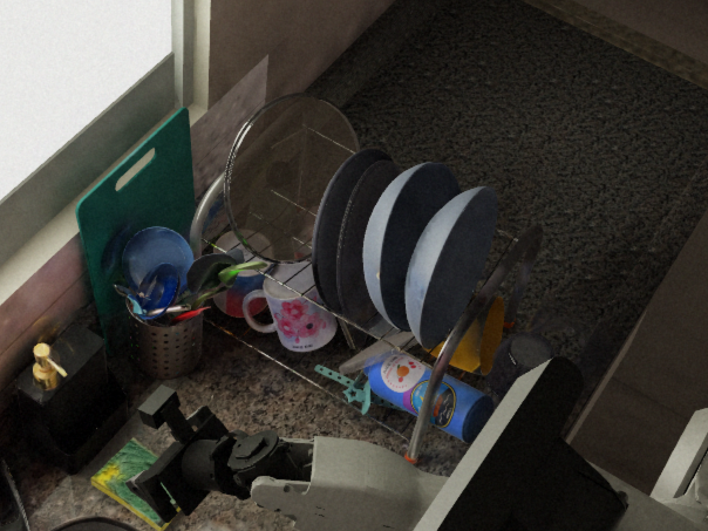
The direct distance between the wire dish rack near (433, 387) and the teal plastic strip near (365, 400) works out to 0.5 ft.
The black soap dispenser caddy near (63, 386) lies at roughly 5.0 ft from the camera.
The teal plastic strip near (365, 400) has a depth from the camera of 5.6 ft.
The estimated depth of the light blue dish near (461, 229) from the camera is 5.4 ft.
Between the surface at (560, 419) and the surface at (254, 297), the nearer to the camera turns out to be the surface at (560, 419).
Straight-line distance, the black soap dispenser caddy near (63, 386) to the surface at (703, 79): 4.0 ft.
The depth of the wire dish rack near (433, 387) is 5.1 ft.
